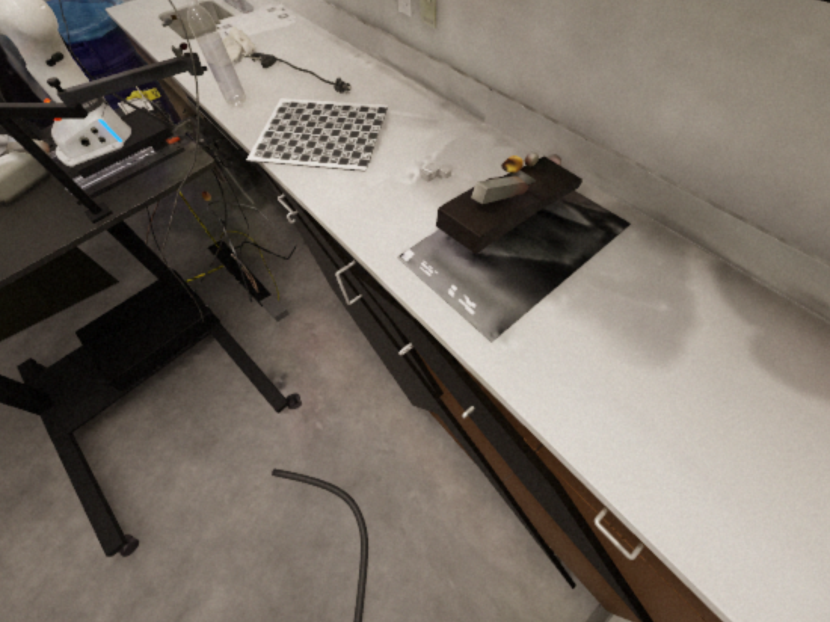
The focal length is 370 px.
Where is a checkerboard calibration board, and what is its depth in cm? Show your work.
Location: (307, 126)
Opposite edges: (264, 129), (377, 138)
Span in pixels = √((377 - 264)² + (138 - 129)²) = 113 px
Physical span ≈ 36.9 cm
Depth = focal length × physical span / span in pixels = 370 × 36.9 / 113 = 120.8 cm
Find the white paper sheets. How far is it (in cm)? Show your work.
Location: (270, 14)
Opposite edges: (223, 30), (287, 12)
Span in pixels = √((287 - 223)² + (30 - 12)²) = 66 px
Physical span ≈ 28.9 cm
Depth = focal length × physical span / span in pixels = 370 × 28.9 / 66 = 162.0 cm
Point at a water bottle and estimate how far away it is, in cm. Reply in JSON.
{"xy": [221, 70], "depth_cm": 117.3}
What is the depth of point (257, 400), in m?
1.64
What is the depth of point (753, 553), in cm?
56.9
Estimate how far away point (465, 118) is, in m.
1.19
